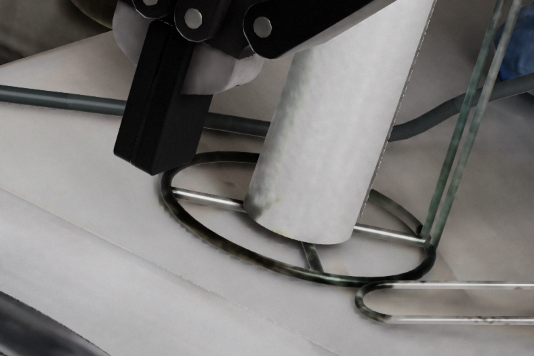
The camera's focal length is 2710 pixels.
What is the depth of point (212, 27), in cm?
65.7
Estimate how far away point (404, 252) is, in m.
1.194
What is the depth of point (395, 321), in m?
1.111
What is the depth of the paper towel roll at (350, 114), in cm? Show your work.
True span ≈ 5.3 cm
Opposite edges: (282, 91), (392, 129)
Apparent span = sqrt((392 - 282)^2 + (129 - 91)^2) = 116 px
Depth = focal length * true span / apparent span = 2710 * 5.3 / 116 = 123.8 cm
